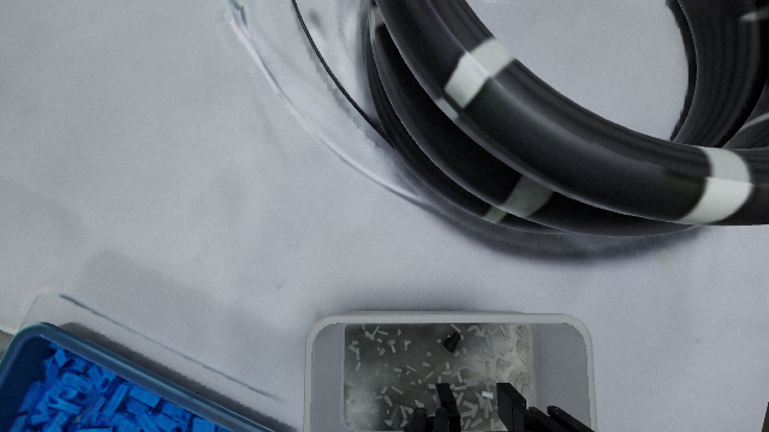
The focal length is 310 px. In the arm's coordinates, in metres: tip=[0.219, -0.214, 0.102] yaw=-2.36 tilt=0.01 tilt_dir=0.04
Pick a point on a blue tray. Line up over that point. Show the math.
Blue tray: pixel (30, 363)
Where the gripper would land: (449, 355)
Error right in the image ≈ -0.314 m
Error up in the image ≈ 0.004 m
Image right, in the arm's axes = (cos(yaw), sin(yaw)) = (cos(-2.36), sin(-2.36)) = (-0.710, -0.704)
Image up, in the arm's axes = (-sin(yaw), cos(yaw)) = (0.704, -0.710)
Move = error right · image right + error up · image up = -0.314 · (-0.710, -0.704) + 0.004 · (0.704, -0.710) = (0.226, 0.218) m
Goal = tip + move = (0.219, -0.214) + (0.226, 0.218) = (0.445, 0.004) m
Distance to move = √(0.226² + 0.218²) = 0.314 m
Already lined up (within 0.02 m)? 0.314 ≥ 0.02, so no
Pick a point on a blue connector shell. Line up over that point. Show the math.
Blue connector shell: pixel (94, 408)
Where the gripper would land: (449, 355)
Error right in the image ≈ -0.271 m
Error up in the image ≈ -0.031 m
Image right, in the arm's axes = (cos(yaw), sin(yaw)) = (cos(-2.36), sin(-2.36)) = (-0.710, -0.704)
Image up, in the arm's axes = (-sin(yaw), cos(yaw)) = (0.704, -0.710)
Move = error right · image right + error up · image up = -0.271 · (-0.710, -0.704) + (-0.031) · (0.704, -0.710) = (0.171, 0.213) m
Goal = tip + move = (0.219, -0.214) + (0.171, 0.213) = (0.390, -0.001) m
Distance to move = √(0.171² + 0.213²) = 0.273 m
Already lined up (within 0.02 m)? 0.273 ≥ 0.02, so no
